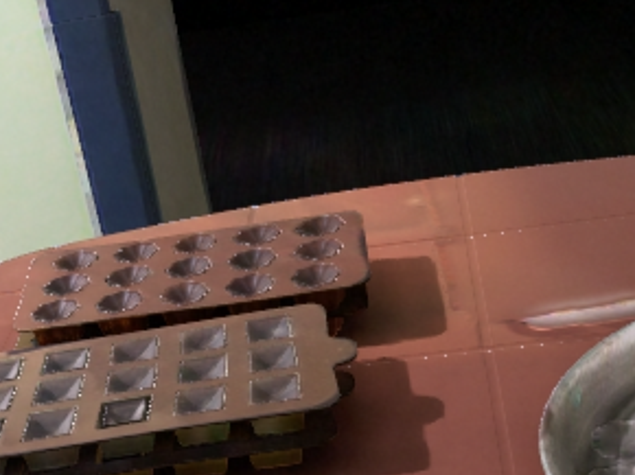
Q1. the depth at the spot at [3, 29] (inches)?
A1. 70.0 inches.

Q2. Out of the spot at [539, 178] and the square mold at [44, 397], which is closer in?
A2. The square mold at [44, 397].

Q3. Can you estimate how far the square mold at [44, 397] is from the spot at [458, 338] (inches)?
A3. 9.2 inches.

